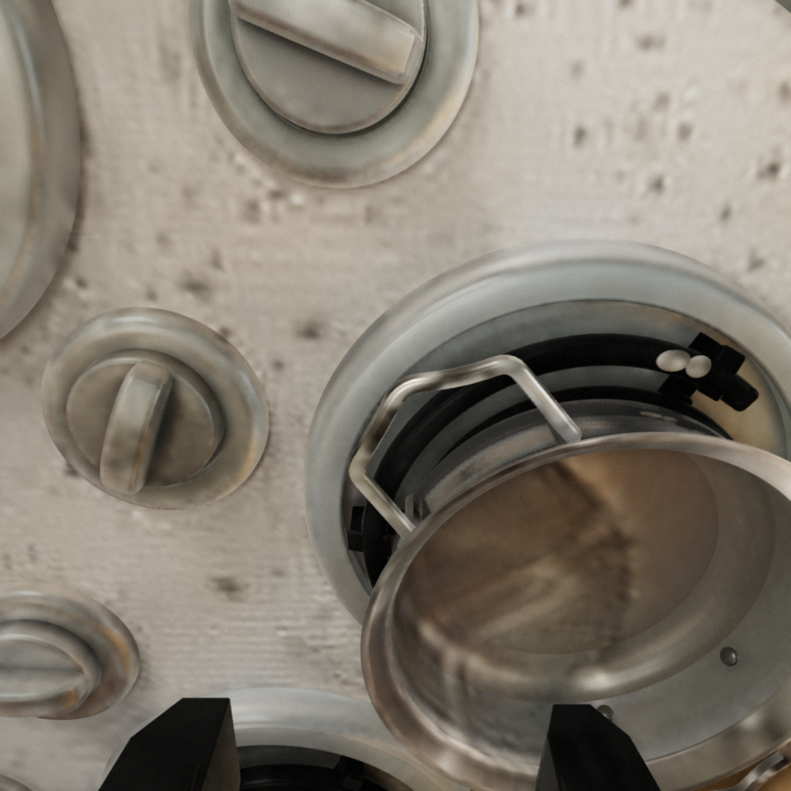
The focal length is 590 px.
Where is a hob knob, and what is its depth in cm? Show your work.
Position in the image: (154, 440)
Edges: (102, 355), (186, 479)
Span in pixels = √((186 − 102)² + (479 − 355)²) = 150 px
Real span ≈ 3.5 cm
Depth = focal length × real span / span in pixels = 590 × 3.5 / 150 = 13.8 cm
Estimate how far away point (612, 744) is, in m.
0.088
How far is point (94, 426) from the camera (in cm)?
13.9
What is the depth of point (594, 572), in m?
0.146
